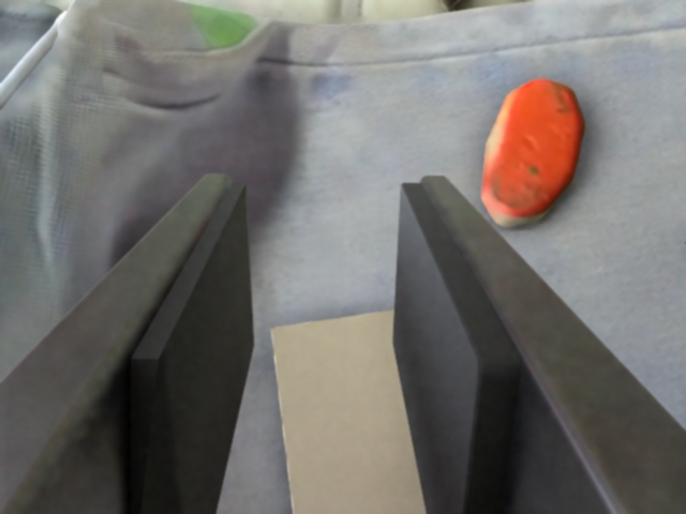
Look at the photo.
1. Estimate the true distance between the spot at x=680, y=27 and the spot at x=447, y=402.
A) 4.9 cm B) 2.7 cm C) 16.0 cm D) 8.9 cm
C)
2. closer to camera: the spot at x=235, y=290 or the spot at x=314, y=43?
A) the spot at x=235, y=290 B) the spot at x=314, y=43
A)
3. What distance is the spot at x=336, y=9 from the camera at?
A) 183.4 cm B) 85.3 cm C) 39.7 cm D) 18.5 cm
D)
